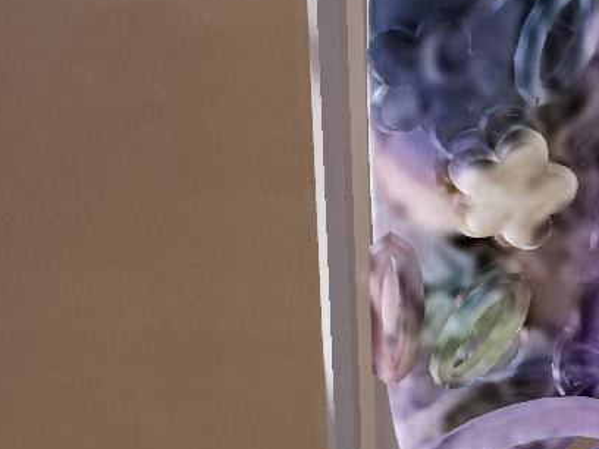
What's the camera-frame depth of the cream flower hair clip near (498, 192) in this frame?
The cream flower hair clip near (498, 192) sits about 14.4 cm away.
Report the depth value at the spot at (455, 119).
About 15.1 cm from the camera.
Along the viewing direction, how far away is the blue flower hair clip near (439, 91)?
Around 14.9 cm.
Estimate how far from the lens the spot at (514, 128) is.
That's 15.1 cm.
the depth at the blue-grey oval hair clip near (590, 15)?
The blue-grey oval hair clip near (590, 15) sits about 14.3 cm away.
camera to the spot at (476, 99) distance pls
It's 15.0 cm away.
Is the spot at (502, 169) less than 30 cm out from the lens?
yes
